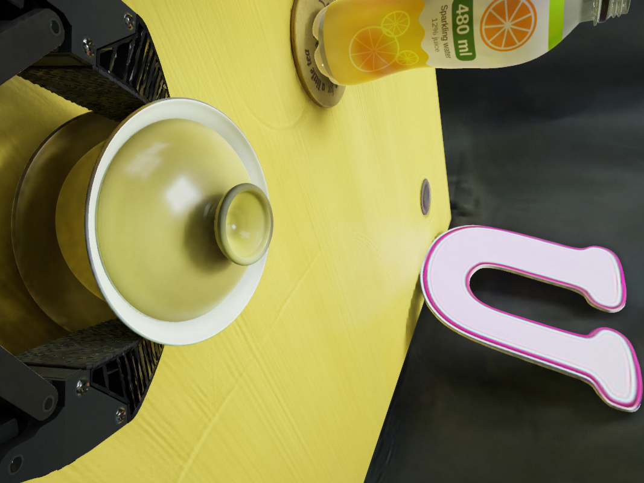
Question: Find the depth of the teacup lid at x=153, y=244. Tell me briefly.
Answer: Maybe 5.5 inches.

Question: Which of the spot at x=197, y=453 and the spot at x=468, y=109 is at the front, depth-wise? Tell me briefly.
Answer: The nearer one is the spot at x=197, y=453.

Question: I'd like the distance from the camera to the spot at x=557, y=155. Tell me briefly.
Answer: About 31.9 inches.

Question: What's the range from the camera to the spot at x=564, y=4? Tell me briefly.
Answer: I'd estimate 10.3 inches.

